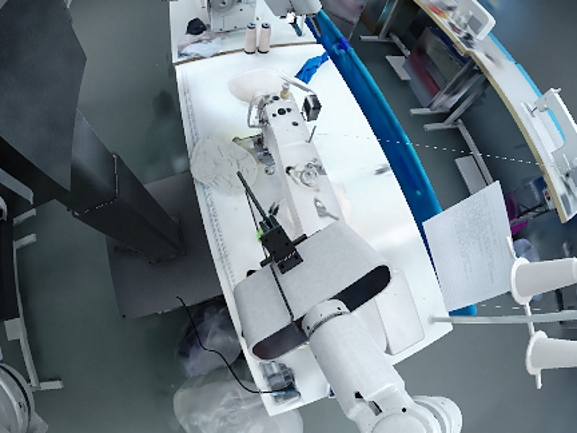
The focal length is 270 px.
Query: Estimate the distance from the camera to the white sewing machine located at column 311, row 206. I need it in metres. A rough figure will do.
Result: 0.45
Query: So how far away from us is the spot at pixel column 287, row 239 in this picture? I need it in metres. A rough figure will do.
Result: 0.29
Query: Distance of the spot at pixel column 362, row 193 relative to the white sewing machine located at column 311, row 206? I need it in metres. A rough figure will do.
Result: 0.32
